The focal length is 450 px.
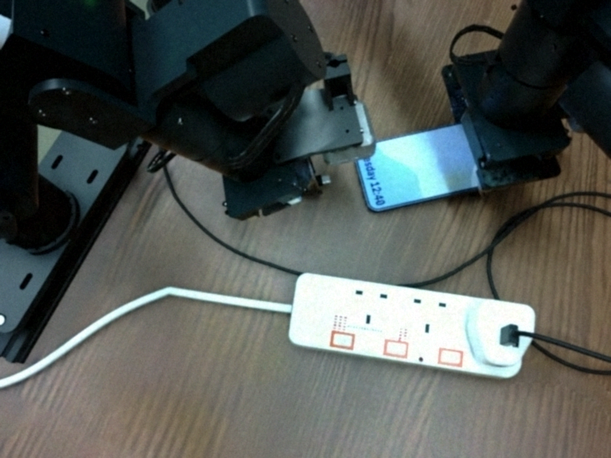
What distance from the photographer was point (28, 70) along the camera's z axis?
0.20 m

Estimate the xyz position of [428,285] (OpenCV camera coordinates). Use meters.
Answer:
(0.118, 0.055, 0.430)

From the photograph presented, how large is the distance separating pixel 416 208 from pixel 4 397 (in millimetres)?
430

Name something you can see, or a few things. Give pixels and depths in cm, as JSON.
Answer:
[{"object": "white socket strip", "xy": [387, 316], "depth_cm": 39.4}, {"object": "black charging cable", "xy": [533, 209], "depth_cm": 44.3}, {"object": "white charger plug", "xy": [497, 312], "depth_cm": 35.6}, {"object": "white cord", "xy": [56, 355], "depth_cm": 41.3}]

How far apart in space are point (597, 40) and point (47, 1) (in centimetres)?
27.6

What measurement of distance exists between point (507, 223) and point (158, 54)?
0.36 m

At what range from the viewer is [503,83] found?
32.2cm

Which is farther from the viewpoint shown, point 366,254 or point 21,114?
point 366,254

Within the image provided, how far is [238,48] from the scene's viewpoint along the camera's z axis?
9.08 inches

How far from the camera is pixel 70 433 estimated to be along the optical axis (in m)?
0.40

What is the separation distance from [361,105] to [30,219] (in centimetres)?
27.6

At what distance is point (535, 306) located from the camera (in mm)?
421

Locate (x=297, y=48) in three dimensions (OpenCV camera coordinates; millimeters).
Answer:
(-4, -95, 236)

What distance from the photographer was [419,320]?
15.41 inches

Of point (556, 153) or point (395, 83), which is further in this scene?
point (395, 83)

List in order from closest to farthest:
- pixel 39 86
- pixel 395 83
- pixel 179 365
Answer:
1. pixel 39 86
2. pixel 179 365
3. pixel 395 83

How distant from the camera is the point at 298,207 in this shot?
1.512ft

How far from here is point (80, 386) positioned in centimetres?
41.1
